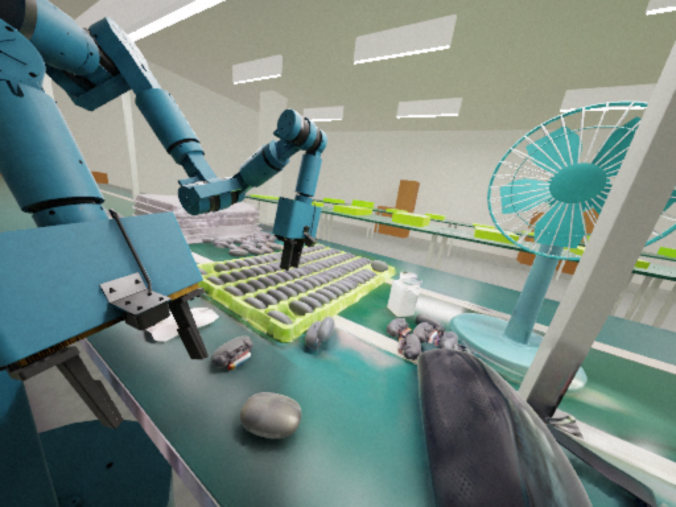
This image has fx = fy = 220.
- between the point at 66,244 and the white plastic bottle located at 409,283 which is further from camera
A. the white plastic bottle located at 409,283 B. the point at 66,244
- A
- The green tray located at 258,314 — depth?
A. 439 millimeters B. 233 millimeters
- A
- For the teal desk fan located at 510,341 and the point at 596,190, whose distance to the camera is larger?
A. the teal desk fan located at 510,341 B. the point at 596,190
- A
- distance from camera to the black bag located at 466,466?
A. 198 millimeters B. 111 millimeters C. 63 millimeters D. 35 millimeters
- A
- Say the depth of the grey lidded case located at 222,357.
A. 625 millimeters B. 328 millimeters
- B
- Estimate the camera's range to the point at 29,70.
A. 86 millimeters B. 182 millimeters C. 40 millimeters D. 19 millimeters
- B
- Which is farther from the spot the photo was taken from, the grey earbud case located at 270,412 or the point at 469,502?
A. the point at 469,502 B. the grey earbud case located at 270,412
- B
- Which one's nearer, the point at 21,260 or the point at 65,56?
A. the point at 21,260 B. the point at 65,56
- A
